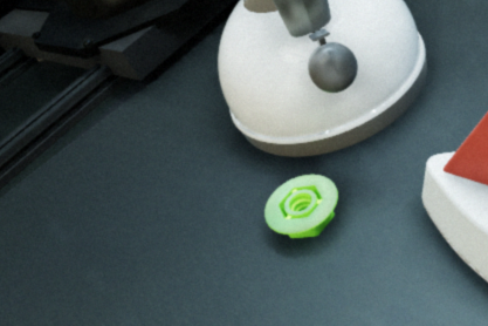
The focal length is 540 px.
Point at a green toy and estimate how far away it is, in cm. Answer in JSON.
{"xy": [293, 214], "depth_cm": 25.2}
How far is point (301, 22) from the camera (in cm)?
25.7
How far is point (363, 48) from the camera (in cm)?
26.9
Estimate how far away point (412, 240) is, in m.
0.234
